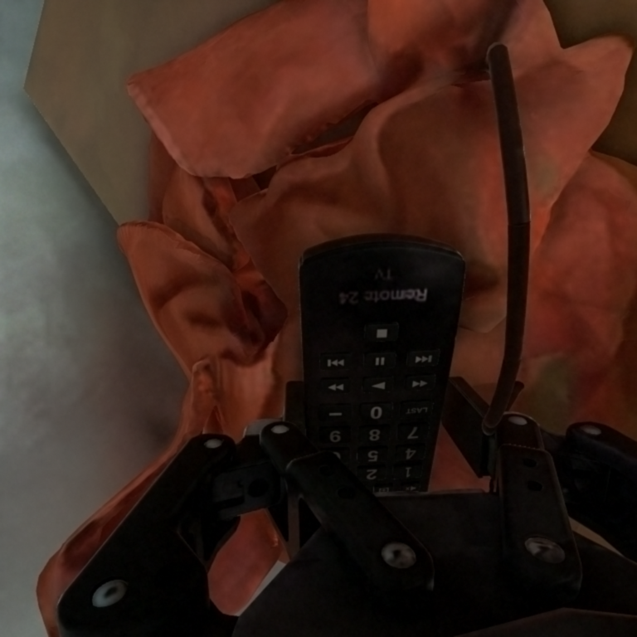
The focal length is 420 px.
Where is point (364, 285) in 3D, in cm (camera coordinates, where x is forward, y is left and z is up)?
(12.2, -1.3, 1.0)

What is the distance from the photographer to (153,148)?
264mm

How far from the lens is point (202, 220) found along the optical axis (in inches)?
7.87

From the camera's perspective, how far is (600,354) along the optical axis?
0.464ft

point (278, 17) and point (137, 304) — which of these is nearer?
point (278, 17)

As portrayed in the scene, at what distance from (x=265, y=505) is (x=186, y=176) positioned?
0.15 m

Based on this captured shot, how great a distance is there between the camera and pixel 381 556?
71 mm

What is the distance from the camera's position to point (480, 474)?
0.451 ft

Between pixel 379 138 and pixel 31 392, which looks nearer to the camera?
pixel 379 138

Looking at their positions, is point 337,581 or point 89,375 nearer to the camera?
point 337,581

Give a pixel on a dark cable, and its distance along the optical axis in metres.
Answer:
(503, 391), 0.106 metres

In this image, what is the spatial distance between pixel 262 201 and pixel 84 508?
0.27 meters

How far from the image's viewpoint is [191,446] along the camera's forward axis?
0.11m

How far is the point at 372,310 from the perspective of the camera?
0.12 metres

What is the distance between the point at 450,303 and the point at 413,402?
0.124ft

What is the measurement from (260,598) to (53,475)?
0.29 m

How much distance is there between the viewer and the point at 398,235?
0.12 meters

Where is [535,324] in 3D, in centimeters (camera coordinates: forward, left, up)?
(14.8, -7.7, -0.2)
